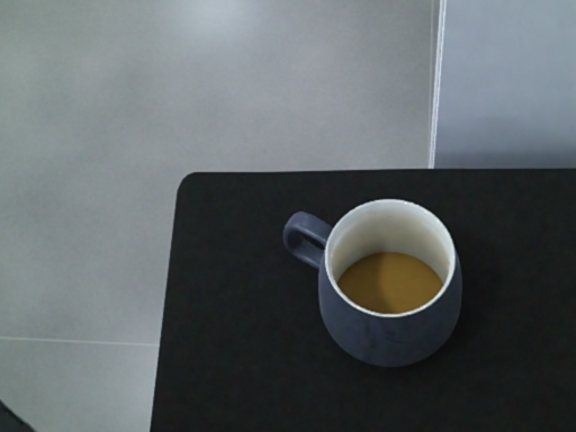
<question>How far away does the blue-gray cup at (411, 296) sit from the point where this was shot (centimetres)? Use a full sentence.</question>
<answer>The blue-gray cup at (411, 296) lies at roughly 74.1 cm from the camera.</answer>
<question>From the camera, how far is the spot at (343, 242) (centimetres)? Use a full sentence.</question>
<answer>Looking through the camera, the spot at (343, 242) is about 72.0 cm away.</answer>
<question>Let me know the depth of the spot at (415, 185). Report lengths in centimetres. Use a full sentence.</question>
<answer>As far as I can tell, the spot at (415, 185) is 79.0 cm from the camera.</answer>
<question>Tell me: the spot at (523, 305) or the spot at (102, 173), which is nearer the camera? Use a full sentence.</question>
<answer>Of the two, the spot at (523, 305) and the spot at (102, 173), the one nearest the camera is the spot at (523, 305).</answer>
